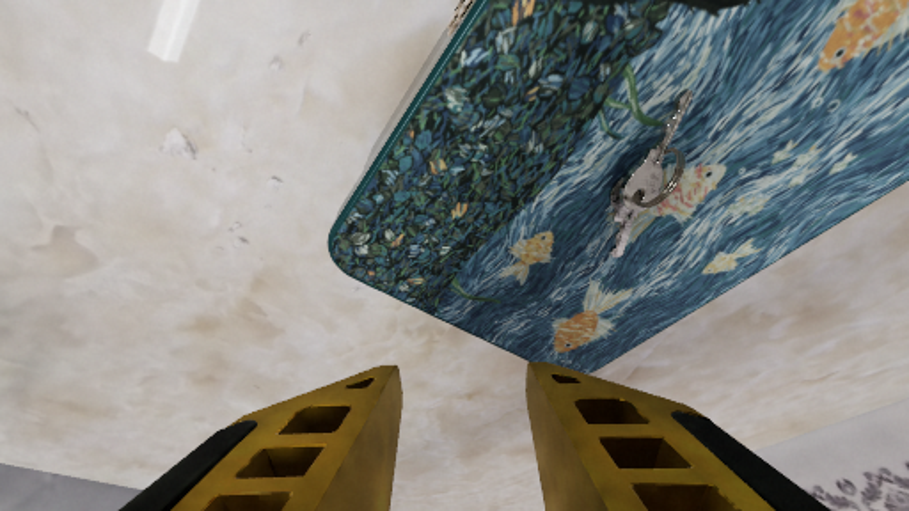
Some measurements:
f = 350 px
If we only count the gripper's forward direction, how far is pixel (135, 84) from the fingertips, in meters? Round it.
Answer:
0.09 meters more.
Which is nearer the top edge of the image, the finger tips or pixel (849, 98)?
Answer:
Pixel (849, 98) is nearer the top of the image than the finger tips.
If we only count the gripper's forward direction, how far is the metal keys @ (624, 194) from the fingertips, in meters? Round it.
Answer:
0.02 meters more.
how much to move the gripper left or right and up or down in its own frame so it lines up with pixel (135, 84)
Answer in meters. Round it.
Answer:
Go 0.14 meters left and 0.07 meters up.
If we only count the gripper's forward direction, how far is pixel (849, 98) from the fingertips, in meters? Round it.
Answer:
0.03 meters more.
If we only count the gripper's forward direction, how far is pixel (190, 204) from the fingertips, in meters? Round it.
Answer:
0.10 meters more.
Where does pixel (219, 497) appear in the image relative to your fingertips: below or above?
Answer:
In the image, pixel (219, 497) is below the fingertips.
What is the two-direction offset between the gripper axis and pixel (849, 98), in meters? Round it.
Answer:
Shift 0.10 meters right and 0.07 meters up.
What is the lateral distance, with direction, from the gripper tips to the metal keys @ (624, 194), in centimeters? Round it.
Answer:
Roughly 4 centimeters right.
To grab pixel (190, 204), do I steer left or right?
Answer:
Confirmed: left.
